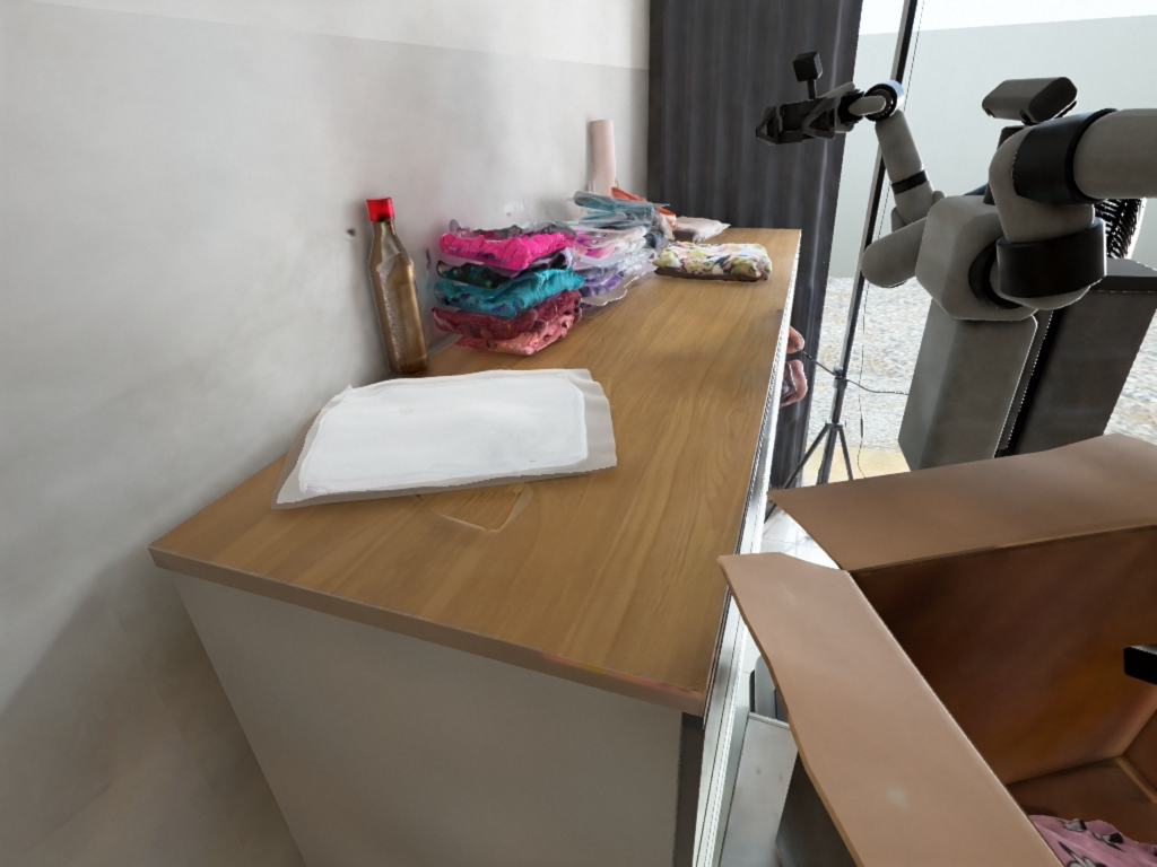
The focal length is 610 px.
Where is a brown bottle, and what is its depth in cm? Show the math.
Position in the image: (397, 309)
Edge pixels: (382, 222), (412, 374)
Span in the image = √((412 - 382)² + (374 - 222)²) = 155 px
Physical span ≈ 19.8 cm
Depth = focal length × physical span / span in the image = 610 × 19.8 / 155 = 77.9 cm
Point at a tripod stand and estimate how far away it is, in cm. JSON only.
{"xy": [825, 465], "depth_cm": 209.5}
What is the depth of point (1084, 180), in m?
0.588
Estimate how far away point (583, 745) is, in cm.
44.9
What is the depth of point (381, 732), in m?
0.544
